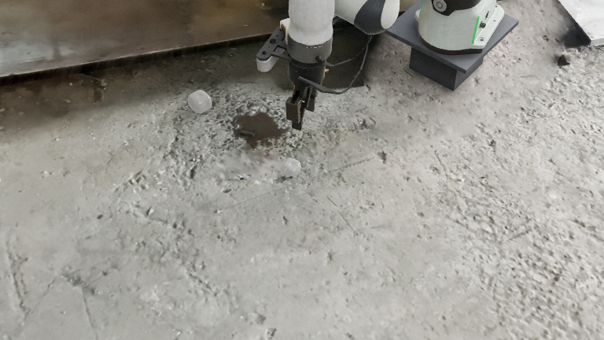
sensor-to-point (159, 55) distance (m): 2.56
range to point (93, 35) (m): 2.60
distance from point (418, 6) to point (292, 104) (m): 0.58
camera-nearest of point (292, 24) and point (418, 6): point (292, 24)
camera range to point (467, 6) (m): 2.32
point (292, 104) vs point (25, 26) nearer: point (292, 104)
